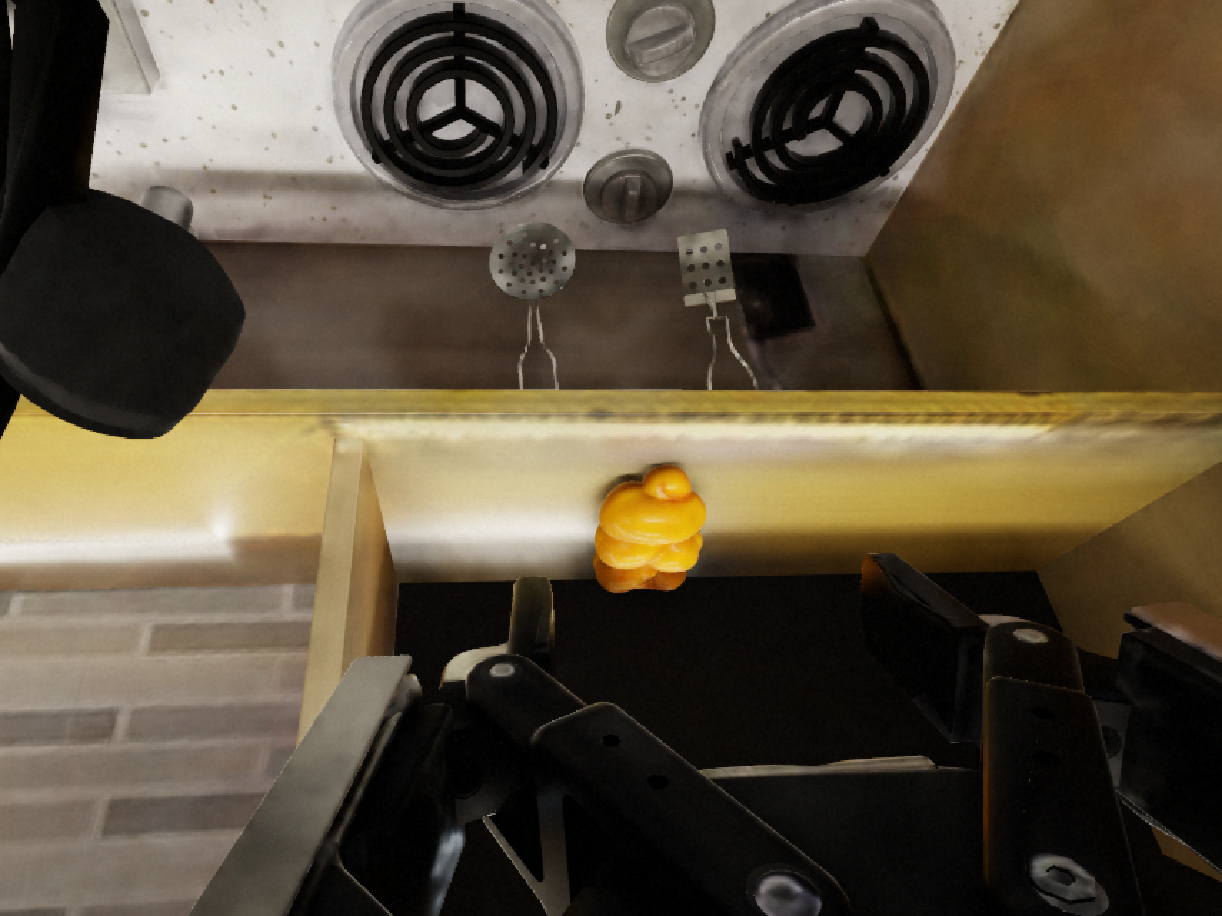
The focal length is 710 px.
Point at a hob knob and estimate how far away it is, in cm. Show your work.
Location: (636, 199)
Opposite edges: (607, 216), (649, 174)
Apparent size = sqrt((649 - 607)**2 + (216 - 174)**2) = 59 px
True size ~ 3.5 cm
Depth = focal length * true size / apparent size = 710 * 3.5 / 59 = 42.1 cm
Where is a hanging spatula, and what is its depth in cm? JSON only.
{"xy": [703, 239], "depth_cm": 39.6}
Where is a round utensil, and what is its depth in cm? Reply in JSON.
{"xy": [506, 269], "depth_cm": 38.7}
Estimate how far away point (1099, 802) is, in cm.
7.3
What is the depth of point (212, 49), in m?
0.359
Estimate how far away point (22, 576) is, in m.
0.292
